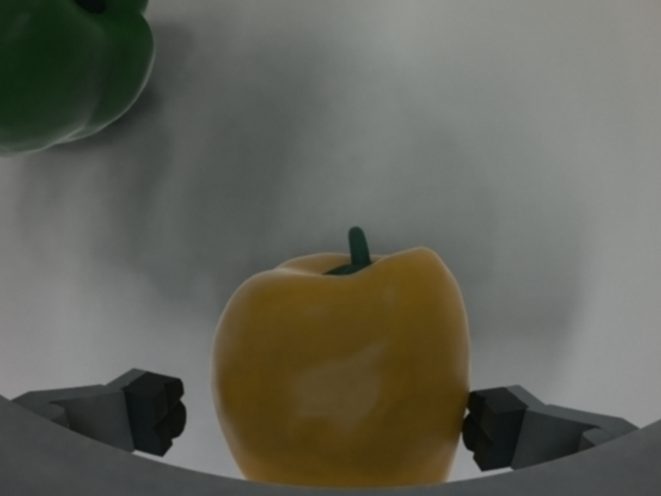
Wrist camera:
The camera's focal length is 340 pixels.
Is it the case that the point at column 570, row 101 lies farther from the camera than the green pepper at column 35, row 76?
Yes

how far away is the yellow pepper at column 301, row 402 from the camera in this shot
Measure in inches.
2.4 in

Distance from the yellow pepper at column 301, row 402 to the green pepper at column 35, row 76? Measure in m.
0.112 m

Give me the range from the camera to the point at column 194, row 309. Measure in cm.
13.6 cm

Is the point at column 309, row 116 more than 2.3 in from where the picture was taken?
Yes

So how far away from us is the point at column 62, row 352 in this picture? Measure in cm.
14.0 cm

